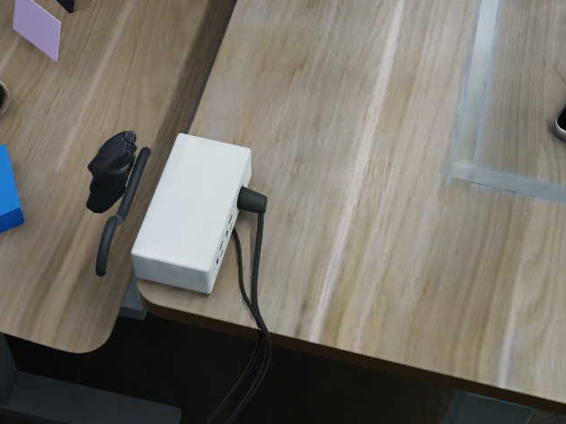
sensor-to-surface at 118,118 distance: 124.1 cm
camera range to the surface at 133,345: 191.7 cm
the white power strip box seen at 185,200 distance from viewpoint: 98.6 cm
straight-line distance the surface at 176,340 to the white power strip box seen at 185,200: 97.4 cm
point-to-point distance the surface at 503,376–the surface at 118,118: 53.9 cm
